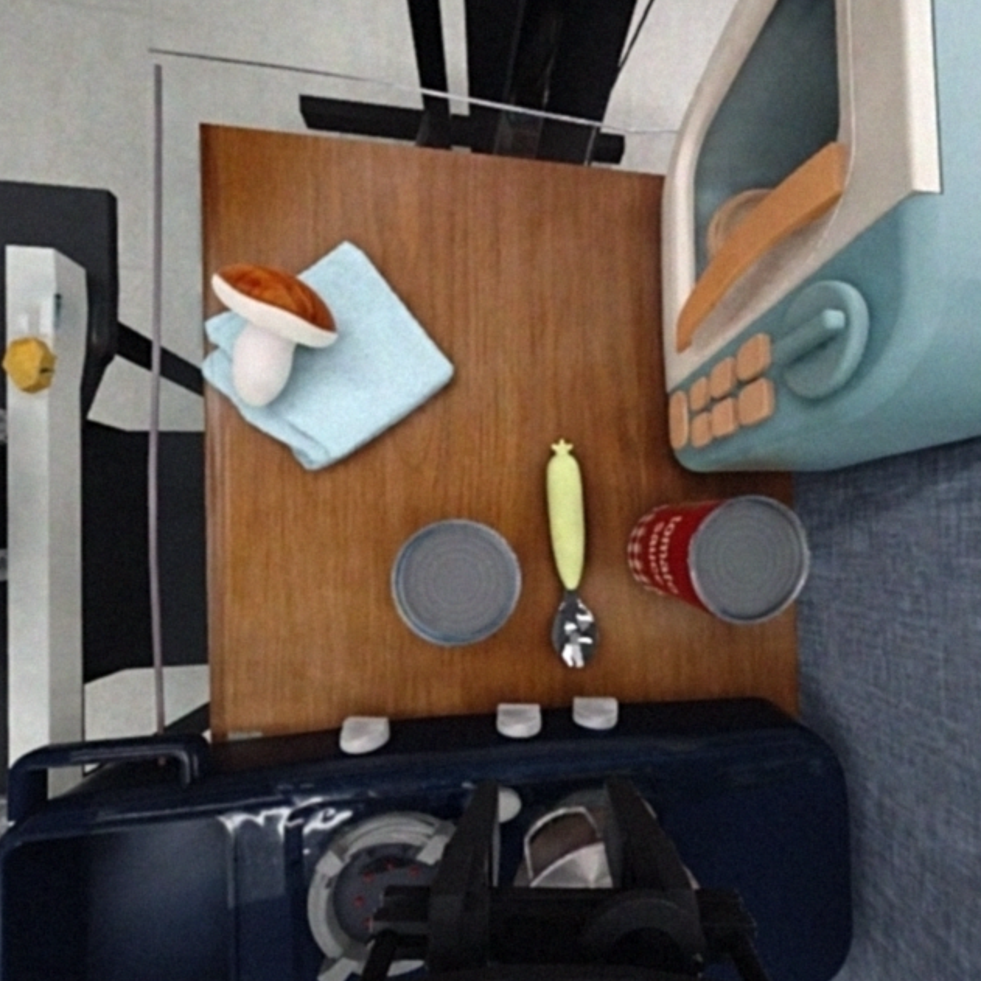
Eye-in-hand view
Prompt: Before I do anything, I need to know how wide the red tomato sauce can near x=751, y=562 is. (Unit: cm) Return JSON.
Response: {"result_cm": 5.9}

Prompt: Checking: how far is the spoon from my camera right now in cm? Return JSON.
Response: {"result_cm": 25.7}

Prompt: What depth does the camera see the red tomato sauce can near x=751, y=562 at in cm? Return JSON.
Response: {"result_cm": 19.1}

